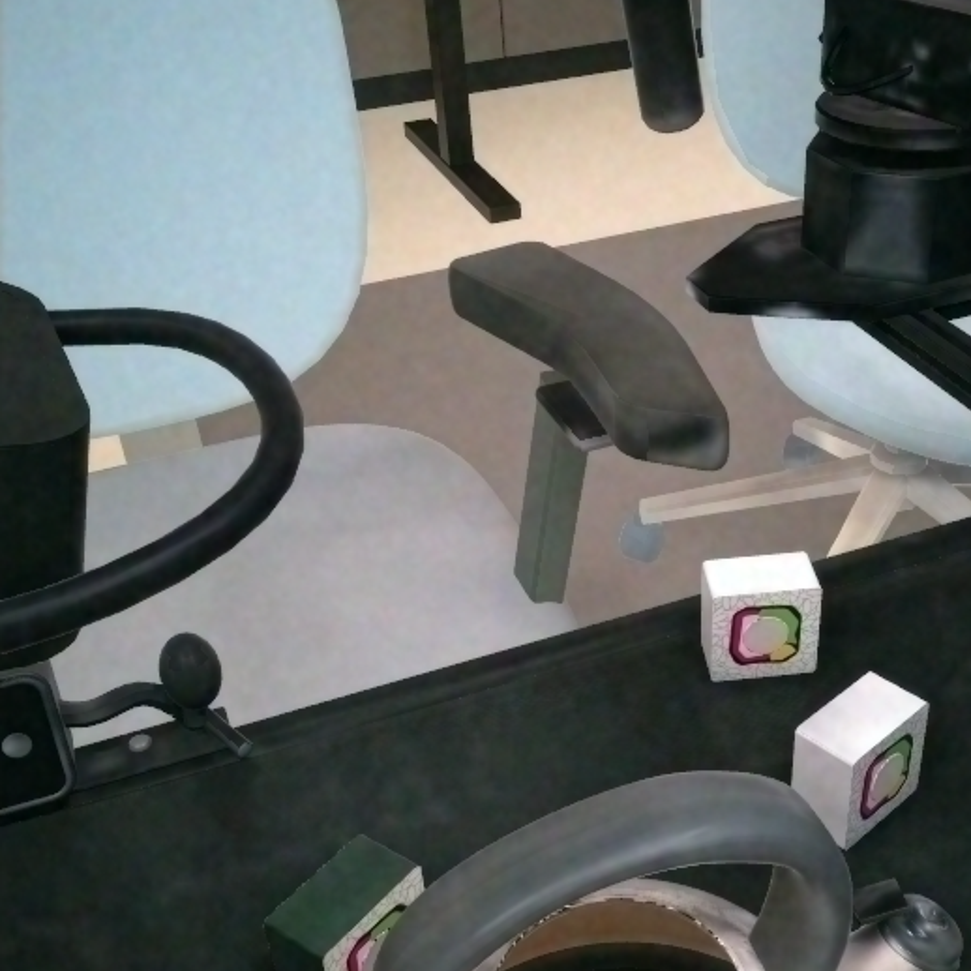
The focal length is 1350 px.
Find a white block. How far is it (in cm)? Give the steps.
Pixel: (748, 623)
Edges: (755, 556), (766, 676)
Span in pixels = √((766 − 755)² + (676 − 556)²) = 121 px
Physical span ≈ 4.2 cm
Distance = focal length × physical span / span in pixels = 1350 × 4.2 / 121 = 46.9 cm
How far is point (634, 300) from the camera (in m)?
0.900
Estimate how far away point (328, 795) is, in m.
0.428
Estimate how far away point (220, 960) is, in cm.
37.8
